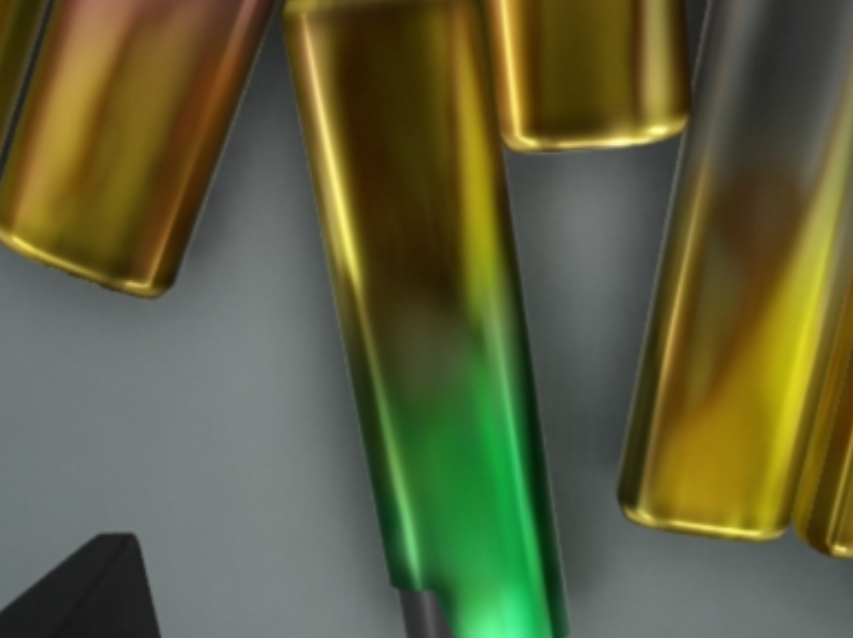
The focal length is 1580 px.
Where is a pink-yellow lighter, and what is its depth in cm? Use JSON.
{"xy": [142, 135], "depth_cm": 16.4}
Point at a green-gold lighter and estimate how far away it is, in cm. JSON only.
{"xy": [478, 541], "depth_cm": 18.4}
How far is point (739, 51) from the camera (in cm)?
16.0
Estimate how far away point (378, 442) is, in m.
0.179
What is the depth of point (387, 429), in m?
0.178
